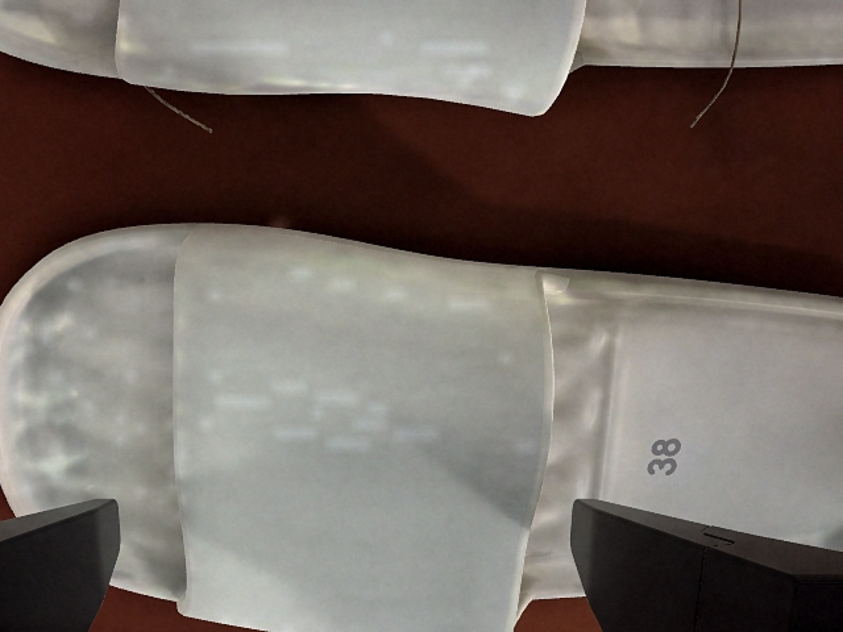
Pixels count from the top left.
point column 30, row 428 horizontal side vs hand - Left
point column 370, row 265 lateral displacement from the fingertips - 0.5 cm to the right
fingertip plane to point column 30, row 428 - 3.6 cm
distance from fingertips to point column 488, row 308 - 4.8 cm
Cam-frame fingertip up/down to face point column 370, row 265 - Up
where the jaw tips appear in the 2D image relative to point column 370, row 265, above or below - Below
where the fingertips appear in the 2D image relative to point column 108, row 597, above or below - Above
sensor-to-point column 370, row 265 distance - 18.8 cm
